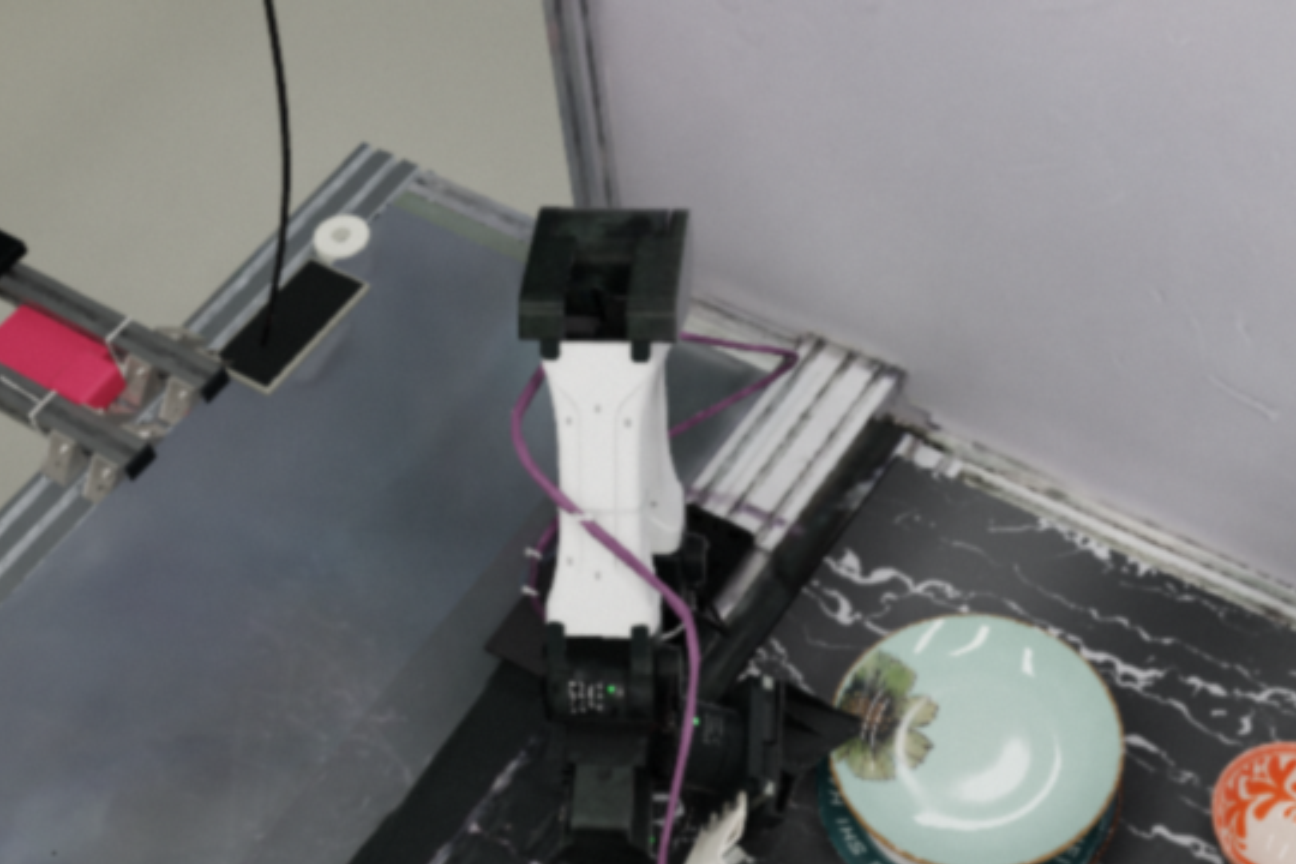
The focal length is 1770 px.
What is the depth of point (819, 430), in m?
1.456
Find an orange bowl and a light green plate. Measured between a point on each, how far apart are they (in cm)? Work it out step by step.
Orange bowl: at (1285, 843), depth: about 121.1 cm
Light green plate: at (982, 754), depth: about 121.8 cm
Gap in the image plane: about 21.4 cm
Depth gap = 121.8 - 121.1 = 0.7 cm
Total distance = sqrt(gap in the image plane^2 + depth gap^2) = sqrt(21.4^2 + 0.7^2) = 21.4 cm
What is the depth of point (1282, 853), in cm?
120.7
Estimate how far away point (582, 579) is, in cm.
104.0
